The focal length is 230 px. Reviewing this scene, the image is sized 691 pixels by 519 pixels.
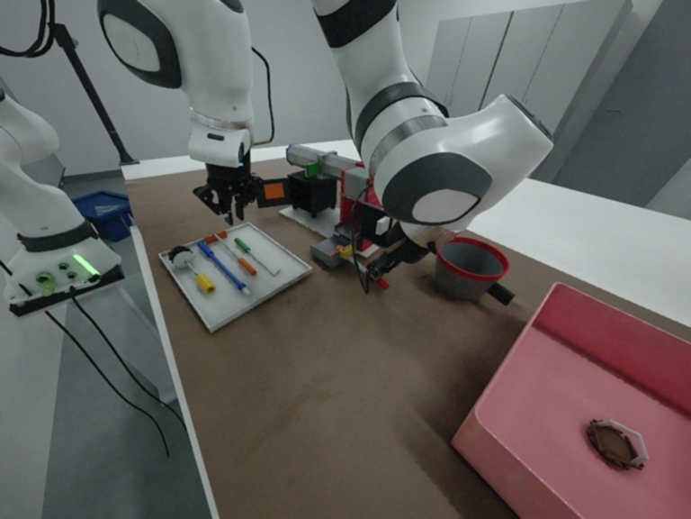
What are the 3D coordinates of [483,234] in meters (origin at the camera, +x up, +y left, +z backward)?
(0.078, -0.433, -0.709)

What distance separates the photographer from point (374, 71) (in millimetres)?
220

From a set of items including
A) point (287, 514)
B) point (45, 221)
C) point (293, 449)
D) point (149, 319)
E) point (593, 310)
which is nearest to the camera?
point (287, 514)

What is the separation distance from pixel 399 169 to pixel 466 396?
13.37 inches

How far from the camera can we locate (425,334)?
1.362 feet

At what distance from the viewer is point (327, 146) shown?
165.9 centimetres

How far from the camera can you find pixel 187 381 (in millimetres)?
334

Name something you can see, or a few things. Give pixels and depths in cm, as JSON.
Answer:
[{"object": "long blue rod", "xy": [243, 287], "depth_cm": 46.3}, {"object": "nest", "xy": [611, 450], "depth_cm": 28.0}, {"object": "rake", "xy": [211, 239], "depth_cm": 59.6}, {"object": "brush", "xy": [181, 252], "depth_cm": 49.6}, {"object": "bucket", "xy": [456, 275], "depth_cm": 44.6}]

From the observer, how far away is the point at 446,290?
48.8cm

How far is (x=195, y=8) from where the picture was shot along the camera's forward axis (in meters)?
0.244

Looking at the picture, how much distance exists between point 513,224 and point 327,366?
0.782m

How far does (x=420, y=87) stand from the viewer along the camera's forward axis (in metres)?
0.233

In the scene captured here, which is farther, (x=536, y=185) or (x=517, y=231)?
(x=536, y=185)

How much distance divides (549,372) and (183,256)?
725 mm

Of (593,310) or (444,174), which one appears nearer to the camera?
(444,174)

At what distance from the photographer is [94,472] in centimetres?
78.8

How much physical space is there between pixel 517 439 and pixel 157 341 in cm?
109.4

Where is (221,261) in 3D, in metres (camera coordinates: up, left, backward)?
(-0.005, 0.298, -0.544)
